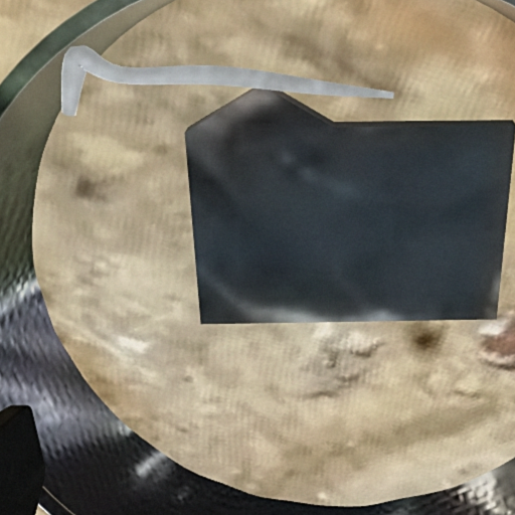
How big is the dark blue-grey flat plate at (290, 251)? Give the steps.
Actual span: about 7.1 cm
Edges: (191, 206), (507, 206)
Span in pixels = 507 - 191 = 316 px
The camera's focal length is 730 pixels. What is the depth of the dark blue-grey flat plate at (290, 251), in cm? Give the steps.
Depth = focal length * actual span / span in pixels = 730 * 7.1 / 316 = 16.4 cm
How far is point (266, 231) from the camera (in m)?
0.17
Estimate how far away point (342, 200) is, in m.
0.16
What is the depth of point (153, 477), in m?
0.20
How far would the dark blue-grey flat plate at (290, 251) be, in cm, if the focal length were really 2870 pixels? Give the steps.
Depth = focal length * actual span / span in pixels = 2870 * 7.1 / 316 = 64.5 cm
